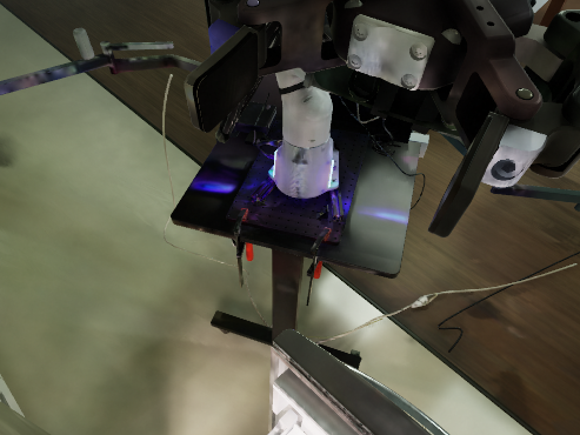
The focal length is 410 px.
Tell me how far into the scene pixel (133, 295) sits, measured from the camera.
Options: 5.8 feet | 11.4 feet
5.8 feet

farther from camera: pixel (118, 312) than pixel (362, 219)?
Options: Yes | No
Yes

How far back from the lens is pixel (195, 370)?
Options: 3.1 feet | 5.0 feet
5.0 feet

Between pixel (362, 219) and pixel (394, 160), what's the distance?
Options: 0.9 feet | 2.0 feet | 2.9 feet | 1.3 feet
0.9 feet

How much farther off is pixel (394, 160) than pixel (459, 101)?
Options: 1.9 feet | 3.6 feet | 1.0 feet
3.6 feet

